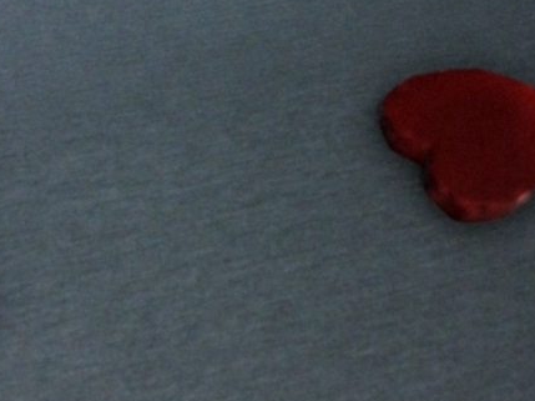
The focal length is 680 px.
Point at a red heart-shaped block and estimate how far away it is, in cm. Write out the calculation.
Position in the image: (500, 151)
Edge pixels: (430, 72), (530, 198)
Size in the image = √((530 − 430)² + (198 − 72)²) = 161 px
True size ≈ 5.9 cm
Depth = focal length × true size ÷ size in the image = 680 × 5.9 ÷ 161 = 24.9 cm
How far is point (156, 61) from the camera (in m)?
0.28
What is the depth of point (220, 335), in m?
0.21
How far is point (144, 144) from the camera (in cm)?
25.5
